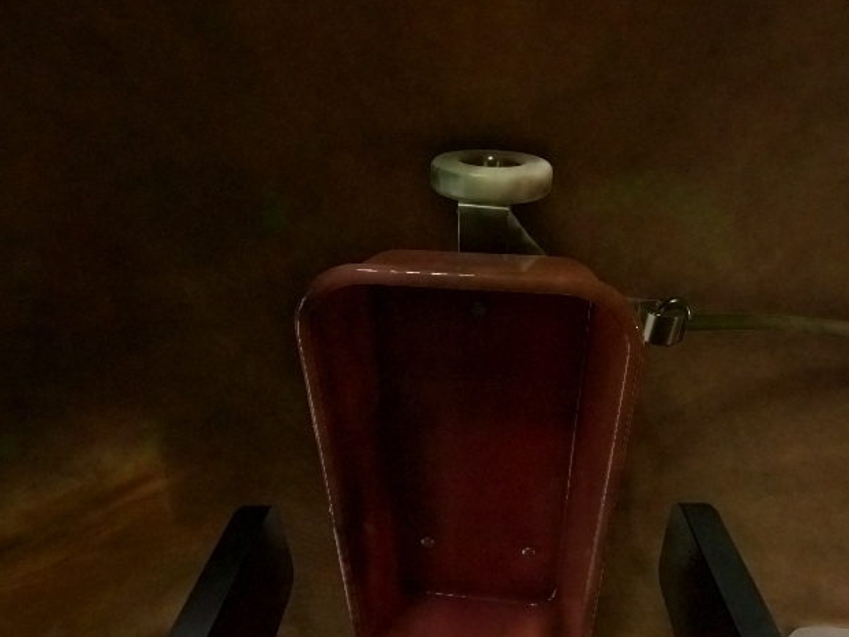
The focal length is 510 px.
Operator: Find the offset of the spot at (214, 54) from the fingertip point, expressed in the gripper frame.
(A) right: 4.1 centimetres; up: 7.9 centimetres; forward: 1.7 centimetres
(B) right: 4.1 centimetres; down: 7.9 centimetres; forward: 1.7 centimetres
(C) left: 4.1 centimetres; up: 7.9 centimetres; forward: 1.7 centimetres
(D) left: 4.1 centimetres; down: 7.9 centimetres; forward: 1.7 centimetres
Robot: (C)
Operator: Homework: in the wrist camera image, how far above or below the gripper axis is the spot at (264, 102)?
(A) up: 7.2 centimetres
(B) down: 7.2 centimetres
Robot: (A)
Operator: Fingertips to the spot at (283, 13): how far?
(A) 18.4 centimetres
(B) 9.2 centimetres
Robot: (B)
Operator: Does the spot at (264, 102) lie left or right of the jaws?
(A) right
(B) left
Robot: (B)
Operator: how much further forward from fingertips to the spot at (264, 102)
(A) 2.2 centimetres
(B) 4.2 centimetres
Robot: (A)
